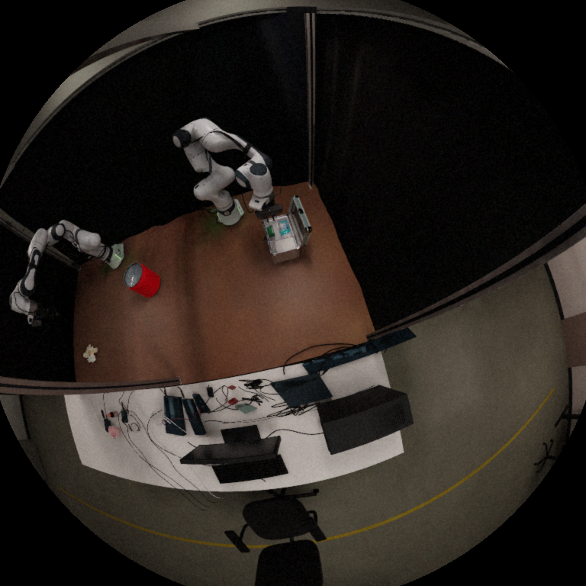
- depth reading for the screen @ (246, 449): 77.8 centimetres
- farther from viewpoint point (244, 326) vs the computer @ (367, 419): point (244, 326)
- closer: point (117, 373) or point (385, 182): point (385, 182)
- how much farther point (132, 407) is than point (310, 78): 37.5 centimetres
